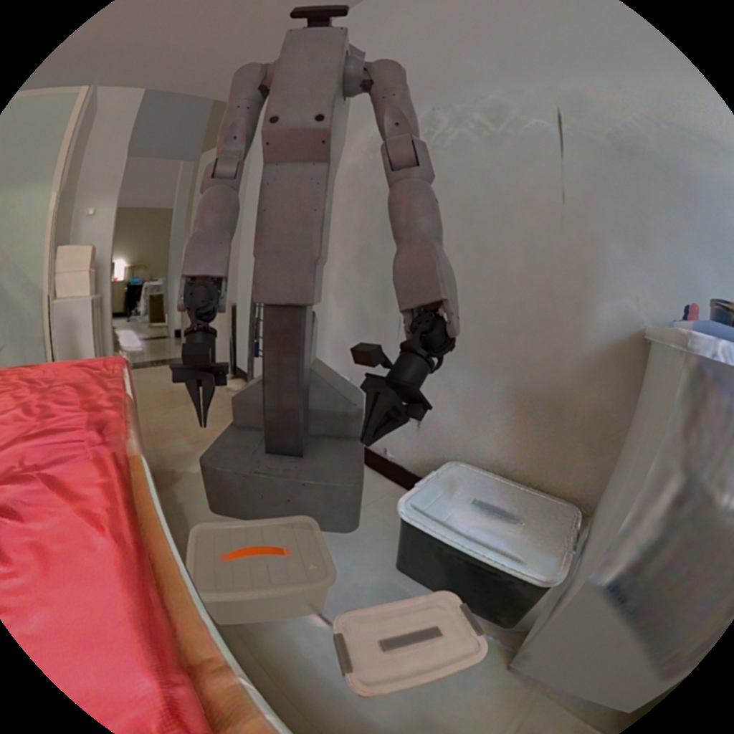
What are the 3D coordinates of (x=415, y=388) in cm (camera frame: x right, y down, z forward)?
(6.7, 2.9, 42.3)

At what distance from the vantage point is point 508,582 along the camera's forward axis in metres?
0.505

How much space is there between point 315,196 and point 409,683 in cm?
106.6

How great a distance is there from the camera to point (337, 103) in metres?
0.611

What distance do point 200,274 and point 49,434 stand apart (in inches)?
16.93

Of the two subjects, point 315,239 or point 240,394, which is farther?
point 240,394

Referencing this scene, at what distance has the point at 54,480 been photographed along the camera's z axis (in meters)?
0.246

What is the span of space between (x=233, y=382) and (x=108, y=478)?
76.16 inches

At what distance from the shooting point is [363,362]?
0.422 m

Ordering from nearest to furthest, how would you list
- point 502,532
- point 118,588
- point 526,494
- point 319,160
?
point 118,588 → point 502,532 → point 319,160 → point 526,494

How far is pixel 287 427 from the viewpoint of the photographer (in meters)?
0.871

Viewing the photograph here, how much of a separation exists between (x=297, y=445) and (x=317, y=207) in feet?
2.206

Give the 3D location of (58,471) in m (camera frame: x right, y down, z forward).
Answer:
(-0.450, 0.152, 0.266)

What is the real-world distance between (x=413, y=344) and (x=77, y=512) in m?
0.526

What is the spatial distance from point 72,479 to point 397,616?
619 millimetres

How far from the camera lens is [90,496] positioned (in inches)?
9.77

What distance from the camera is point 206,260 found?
489 mm

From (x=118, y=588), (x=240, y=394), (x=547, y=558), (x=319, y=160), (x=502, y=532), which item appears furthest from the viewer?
(x=240, y=394)

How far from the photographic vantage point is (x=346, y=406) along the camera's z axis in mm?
1022

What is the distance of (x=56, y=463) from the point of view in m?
0.278

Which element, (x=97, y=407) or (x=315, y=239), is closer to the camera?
(x=97, y=407)

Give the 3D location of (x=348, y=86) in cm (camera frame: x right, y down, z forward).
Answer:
(-5.4, -83.4, 64.2)
